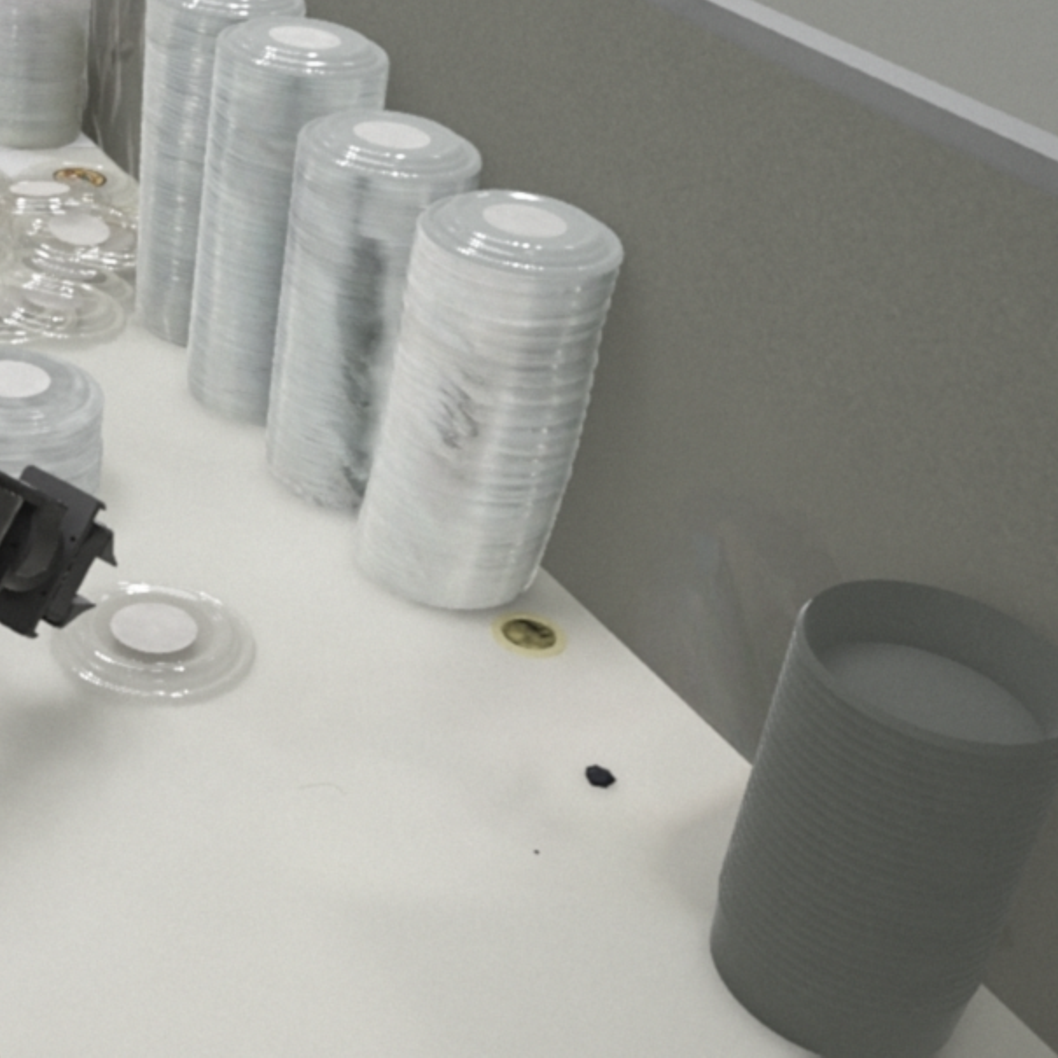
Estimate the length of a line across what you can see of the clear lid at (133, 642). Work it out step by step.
Real size ≈ 15.3 cm
Edge pixels: (49, 642), (255, 642)
Size in pixels = 255 − 49 = 206 px
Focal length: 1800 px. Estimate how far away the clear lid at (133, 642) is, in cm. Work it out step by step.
Depth = focal length × real size ÷ size in pixels = 1800 × 15.3 ÷ 206 = 133.7 cm
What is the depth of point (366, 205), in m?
1.447
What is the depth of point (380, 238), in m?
1.457
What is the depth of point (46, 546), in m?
1.151
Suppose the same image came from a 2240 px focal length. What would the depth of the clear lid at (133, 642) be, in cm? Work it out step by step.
Depth = focal length × real size ÷ size in pixels = 2240 × 15.3 ÷ 206 = 166.4 cm
